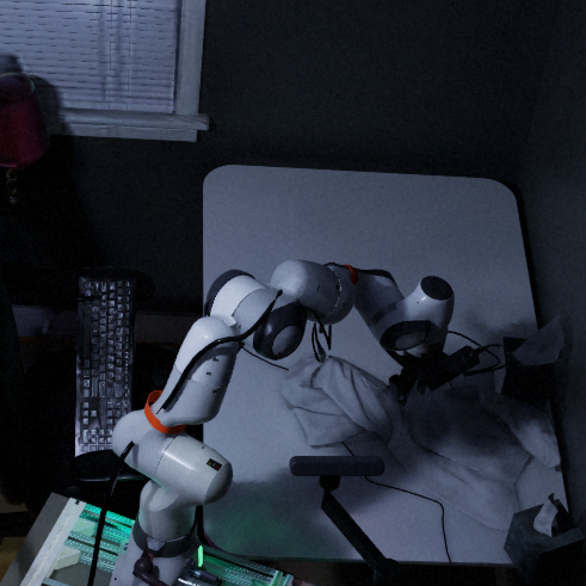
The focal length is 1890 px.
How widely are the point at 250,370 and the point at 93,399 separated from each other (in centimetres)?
40.9

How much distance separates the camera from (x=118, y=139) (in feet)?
15.660

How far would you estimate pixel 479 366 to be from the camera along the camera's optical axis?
437.9 centimetres

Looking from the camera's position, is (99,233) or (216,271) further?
(99,233)

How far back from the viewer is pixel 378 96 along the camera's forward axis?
15.379ft

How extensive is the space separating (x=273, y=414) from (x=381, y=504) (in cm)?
33.0

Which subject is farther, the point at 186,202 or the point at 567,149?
the point at 186,202

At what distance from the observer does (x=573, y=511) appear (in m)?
4.122

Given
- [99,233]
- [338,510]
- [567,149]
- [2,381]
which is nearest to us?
[338,510]

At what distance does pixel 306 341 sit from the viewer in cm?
438.4

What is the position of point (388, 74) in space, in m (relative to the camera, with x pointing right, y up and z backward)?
(0.235, 0.537, -4.637)

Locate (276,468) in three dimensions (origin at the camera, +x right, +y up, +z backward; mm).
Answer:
(-37, -383, -4122)

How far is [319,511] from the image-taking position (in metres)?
4.053

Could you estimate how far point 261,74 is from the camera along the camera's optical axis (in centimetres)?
462.8

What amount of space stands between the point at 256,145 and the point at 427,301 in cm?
113.1

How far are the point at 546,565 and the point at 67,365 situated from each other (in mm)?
1339

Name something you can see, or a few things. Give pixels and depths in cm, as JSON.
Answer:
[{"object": "white cloth", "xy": [347, 394], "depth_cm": 420.6}, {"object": "bedside lamp", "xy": [4, 109], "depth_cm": 441.4}, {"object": "keyboard", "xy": [98, 328], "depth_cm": 449.1}, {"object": "blue gray tissue box", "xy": [540, 562], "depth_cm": 390.4}]

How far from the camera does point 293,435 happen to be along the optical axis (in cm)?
419.0
